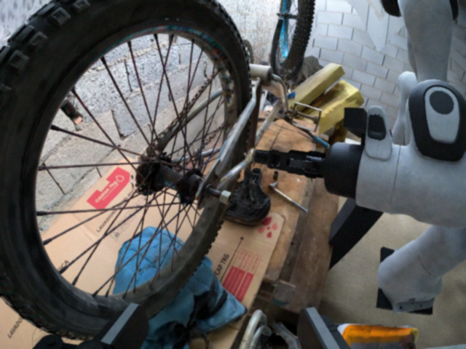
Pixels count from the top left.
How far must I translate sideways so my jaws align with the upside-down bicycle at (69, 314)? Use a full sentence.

The arm's lateral step to align the jaws with the upside-down bicycle is 14.8 cm to the left.

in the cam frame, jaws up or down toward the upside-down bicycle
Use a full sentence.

Judging by the wrist camera, the tool tip reaches alignment with the upside-down bicycle by moving down.

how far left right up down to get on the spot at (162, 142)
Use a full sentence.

To center the spot at (162, 142) on the tool axis, the gripper moves 11.0 cm to the left and 13.4 cm up.

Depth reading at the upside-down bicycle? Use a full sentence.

Measured from the camera, the upside-down bicycle is 11.8 cm away.

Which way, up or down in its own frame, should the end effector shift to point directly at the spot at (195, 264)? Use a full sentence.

In the tool frame, the vertical direction toward the spot at (195, 264) is down.

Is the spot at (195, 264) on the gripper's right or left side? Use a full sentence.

Measured against the claw, the spot at (195, 264) lies left.

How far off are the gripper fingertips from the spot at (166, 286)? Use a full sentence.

The spot at (166, 286) is located 27.6 cm from the end effector's fingertips.

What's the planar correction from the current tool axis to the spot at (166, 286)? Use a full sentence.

The in-plane displacement from the gripper axis to the spot at (166, 286) amounts to 11.3 cm to the left and 12.0 cm down.

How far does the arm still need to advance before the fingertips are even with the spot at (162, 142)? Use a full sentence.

The gripper's remaining advance to be level with the spot at (162, 142) is 22.9 cm.

